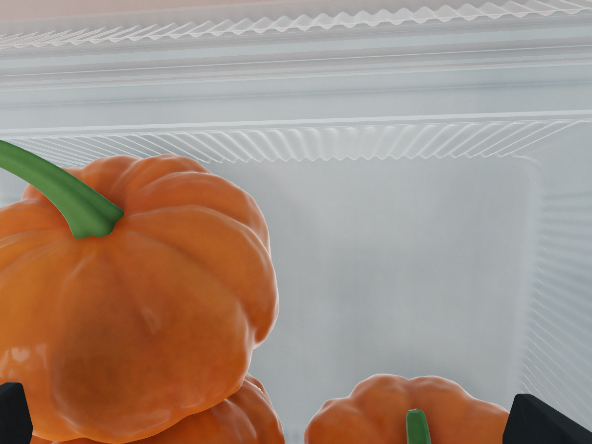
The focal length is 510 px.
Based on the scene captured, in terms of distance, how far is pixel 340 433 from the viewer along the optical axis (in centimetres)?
16.2

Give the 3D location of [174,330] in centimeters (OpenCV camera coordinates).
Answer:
(-2.7, 2.5, 11.5)

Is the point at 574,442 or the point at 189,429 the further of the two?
the point at 189,429

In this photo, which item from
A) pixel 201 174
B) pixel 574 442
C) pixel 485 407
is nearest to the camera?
pixel 574 442

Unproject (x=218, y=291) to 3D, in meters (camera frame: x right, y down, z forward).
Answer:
(-0.018, 0.017, 0.122)

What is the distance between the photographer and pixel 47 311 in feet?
0.38

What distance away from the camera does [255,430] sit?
6.33 inches

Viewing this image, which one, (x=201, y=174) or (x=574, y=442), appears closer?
(x=574, y=442)

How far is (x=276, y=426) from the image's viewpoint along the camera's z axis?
0.17 metres

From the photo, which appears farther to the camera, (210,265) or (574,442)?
(210,265)

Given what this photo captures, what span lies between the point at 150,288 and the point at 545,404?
8.5cm

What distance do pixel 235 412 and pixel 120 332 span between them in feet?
0.20

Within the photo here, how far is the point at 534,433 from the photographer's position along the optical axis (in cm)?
9.6

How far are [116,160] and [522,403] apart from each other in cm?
12.4

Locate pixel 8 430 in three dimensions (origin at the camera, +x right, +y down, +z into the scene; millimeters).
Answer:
(-54, 39, 96)

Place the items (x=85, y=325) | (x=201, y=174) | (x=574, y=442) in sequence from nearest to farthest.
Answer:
(x=574, y=442), (x=85, y=325), (x=201, y=174)

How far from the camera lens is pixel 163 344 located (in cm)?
11.6

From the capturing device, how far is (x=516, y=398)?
0.10m

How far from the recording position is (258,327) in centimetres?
13.9

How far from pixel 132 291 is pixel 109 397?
24 millimetres

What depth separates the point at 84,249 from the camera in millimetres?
125

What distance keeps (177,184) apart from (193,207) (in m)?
0.01
